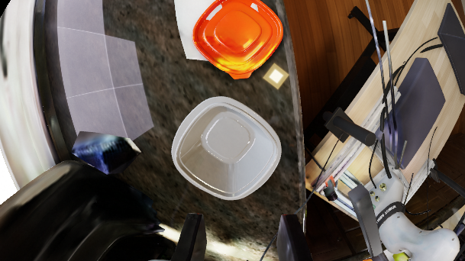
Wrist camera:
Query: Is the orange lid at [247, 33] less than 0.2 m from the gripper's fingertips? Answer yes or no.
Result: No
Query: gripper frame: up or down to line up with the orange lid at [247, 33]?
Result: Up
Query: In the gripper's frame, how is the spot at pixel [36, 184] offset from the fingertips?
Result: 0.416 m left, 0.081 m down and 0.107 m forward
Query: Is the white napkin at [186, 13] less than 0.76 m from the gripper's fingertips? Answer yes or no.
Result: Yes
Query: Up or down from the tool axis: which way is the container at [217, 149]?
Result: Down
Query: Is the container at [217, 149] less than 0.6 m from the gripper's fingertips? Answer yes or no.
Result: Yes
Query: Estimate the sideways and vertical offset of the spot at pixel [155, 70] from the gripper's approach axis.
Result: 0.176 m left and 0.092 m up
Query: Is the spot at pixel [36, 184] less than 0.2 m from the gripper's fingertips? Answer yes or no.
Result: No
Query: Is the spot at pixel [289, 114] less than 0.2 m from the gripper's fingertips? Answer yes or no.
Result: No
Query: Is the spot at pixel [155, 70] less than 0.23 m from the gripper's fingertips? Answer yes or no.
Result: No
